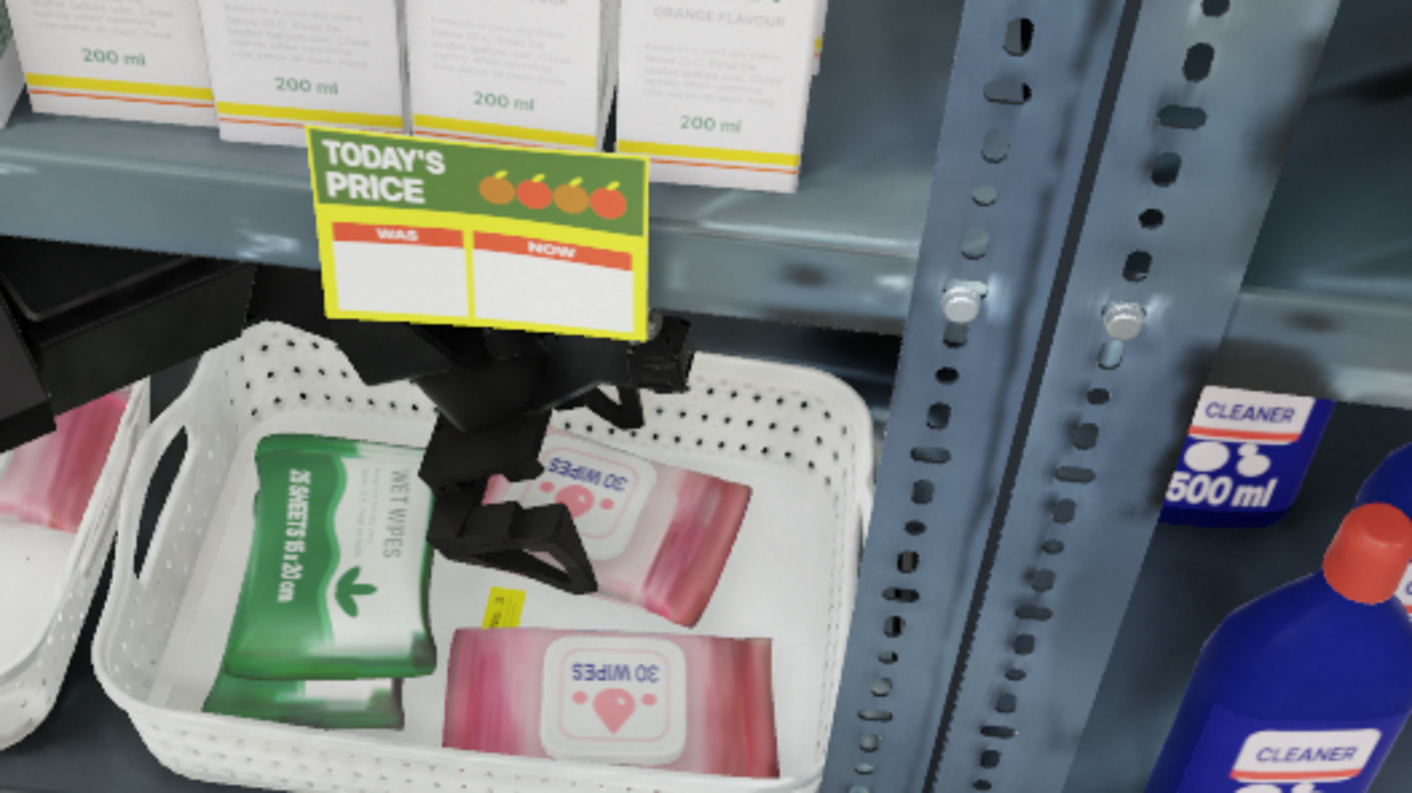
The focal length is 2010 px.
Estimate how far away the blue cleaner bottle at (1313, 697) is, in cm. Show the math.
Physical span ≈ 9.6 cm
Edges: (1208, 639), (1392, 742)
Span in the image = √((1392 - 1208)² + (742 - 639)²) = 211 px
Depth = focal length · physical span / span in the image = 2010 · 9.6 / 211 = 91.5 cm
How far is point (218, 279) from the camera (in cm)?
82.8
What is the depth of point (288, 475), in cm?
97.5
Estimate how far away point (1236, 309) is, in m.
0.641
